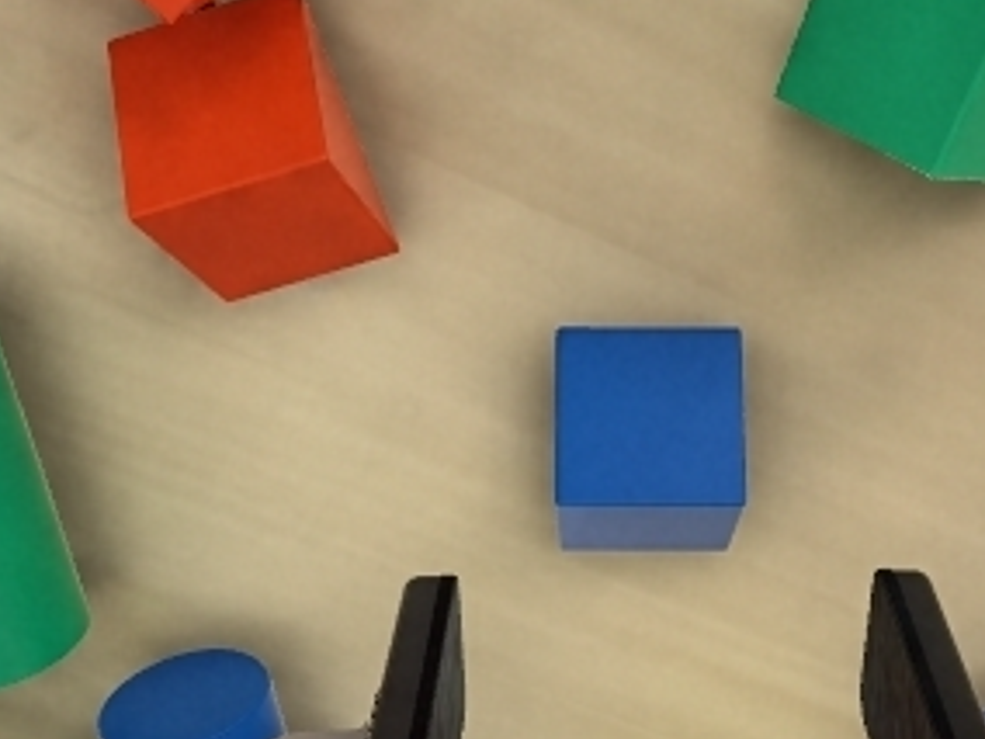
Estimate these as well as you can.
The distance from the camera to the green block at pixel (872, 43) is 18.1 centimeters.
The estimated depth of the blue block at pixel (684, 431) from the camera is 20.6 centimeters.
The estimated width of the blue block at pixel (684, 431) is 2.9 centimeters.
